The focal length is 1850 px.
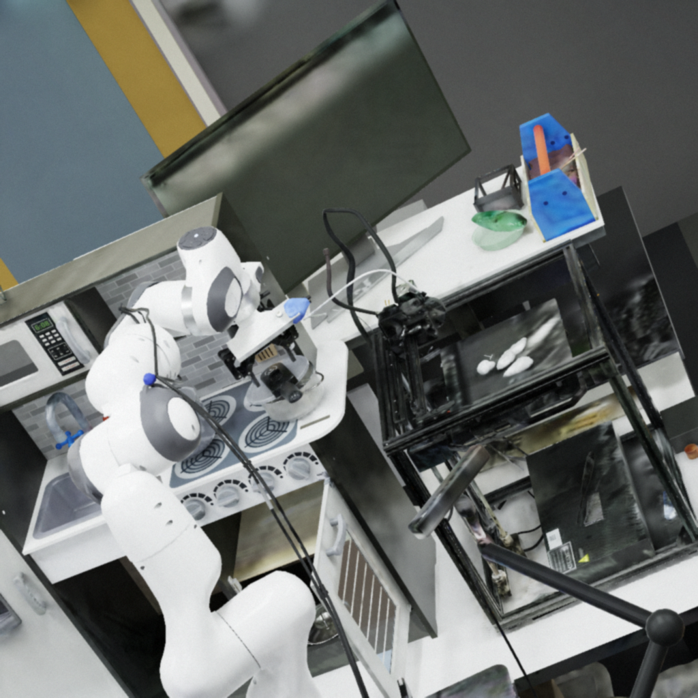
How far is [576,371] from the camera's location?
10.237 ft

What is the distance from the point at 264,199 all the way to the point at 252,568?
70.8 cm

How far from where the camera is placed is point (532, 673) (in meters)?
3.302

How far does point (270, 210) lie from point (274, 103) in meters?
0.208

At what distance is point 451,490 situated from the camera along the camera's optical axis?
2737mm

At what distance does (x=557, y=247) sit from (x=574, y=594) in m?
0.991

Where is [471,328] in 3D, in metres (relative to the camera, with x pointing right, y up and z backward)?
(0.249, 0.042, -3.775)

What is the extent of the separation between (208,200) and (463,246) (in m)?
0.573

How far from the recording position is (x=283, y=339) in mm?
3272

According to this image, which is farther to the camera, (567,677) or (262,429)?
(567,677)

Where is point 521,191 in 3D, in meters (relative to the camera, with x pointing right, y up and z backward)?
(0.342, 0.311, -3.664)

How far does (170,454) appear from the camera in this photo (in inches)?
105.18

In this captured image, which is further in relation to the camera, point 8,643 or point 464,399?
point 8,643

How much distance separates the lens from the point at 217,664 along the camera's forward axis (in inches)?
105.16

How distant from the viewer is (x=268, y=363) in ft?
11.487

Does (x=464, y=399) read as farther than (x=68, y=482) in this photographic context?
No

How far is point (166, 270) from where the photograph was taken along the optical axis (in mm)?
3396

